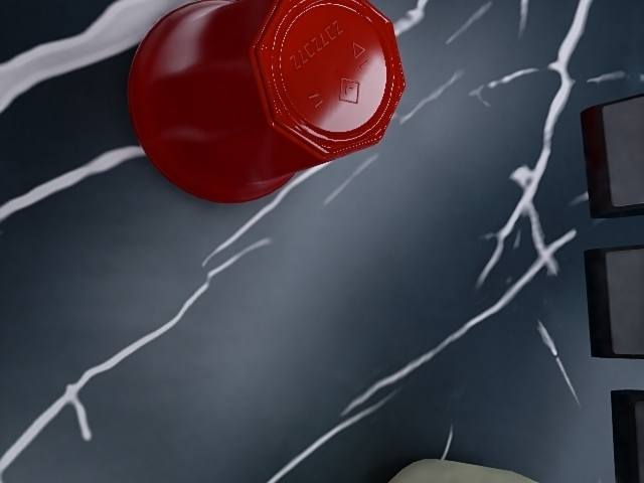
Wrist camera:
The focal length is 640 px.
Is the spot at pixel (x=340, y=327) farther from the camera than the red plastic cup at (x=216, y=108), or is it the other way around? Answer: I think the spot at pixel (x=340, y=327).
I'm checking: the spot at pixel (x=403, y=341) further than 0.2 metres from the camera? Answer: yes
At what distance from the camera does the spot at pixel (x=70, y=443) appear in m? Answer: It's about 0.218 metres away.
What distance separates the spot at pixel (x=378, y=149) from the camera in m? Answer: It's about 0.275 metres away.
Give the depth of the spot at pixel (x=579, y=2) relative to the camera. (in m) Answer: Somewhere near 0.334 metres.
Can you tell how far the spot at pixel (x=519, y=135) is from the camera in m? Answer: It's roughly 0.318 metres from the lens.
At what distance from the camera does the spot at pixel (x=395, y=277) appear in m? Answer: That's 0.284 metres.
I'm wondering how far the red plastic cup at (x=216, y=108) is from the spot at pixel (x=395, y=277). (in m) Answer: I'd say 0.132 metres.
